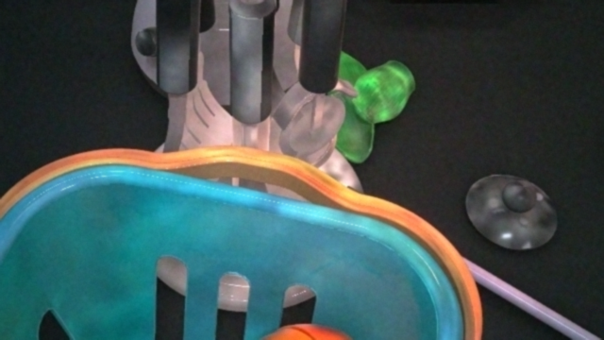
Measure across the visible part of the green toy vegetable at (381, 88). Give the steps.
True size ~ 3.7 cm
Edge pixels: (373, 68), (394, 117)
Size in the image = sqrt((394 - 373)**2 + (117 - 68)**2) = 53 px
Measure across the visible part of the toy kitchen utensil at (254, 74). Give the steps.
True size ~ 1.8 cm
Edge pixels: (230, 74), (272, 74)
Size in the image = 272 - 230 = 42 px
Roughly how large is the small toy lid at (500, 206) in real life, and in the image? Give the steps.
True size ~ 5.6 cm
Edge pixels: (468, 190), (553, 233)
Size in the image = sqrt((553 - 468)**2 + (233 - 190)**2) = 95 px
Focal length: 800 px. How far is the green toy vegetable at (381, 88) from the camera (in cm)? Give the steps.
Depth = focal length * true size / size in the image = 800 * 3.7 / 53 = 55.8 cm
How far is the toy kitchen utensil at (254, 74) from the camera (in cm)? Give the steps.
Depth = focal length * true size / size in the image = 800 * 1.8 / 42 = 34.3 cm
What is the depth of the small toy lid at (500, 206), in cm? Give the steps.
Depth = focal length * true size / size in the image = 800 * 5.6 / 95 = 47.2 cm
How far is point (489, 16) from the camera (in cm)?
61.2
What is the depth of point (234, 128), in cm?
41.6
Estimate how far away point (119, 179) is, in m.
0.323
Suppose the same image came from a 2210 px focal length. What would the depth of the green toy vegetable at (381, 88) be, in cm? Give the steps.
Depth = focal length * true size / size in the image = 2210 * 3.7 / 53 = 154.3 cm
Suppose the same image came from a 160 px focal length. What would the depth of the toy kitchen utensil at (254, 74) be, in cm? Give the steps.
Depth = focal length * true size / size in the image = 160 * 1.8 / 42 = 6.9 cm
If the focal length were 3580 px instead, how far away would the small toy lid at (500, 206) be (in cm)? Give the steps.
Depth = focal length * true size / size in the image = 3580 * 5.6 / 95 = 211.0 cm
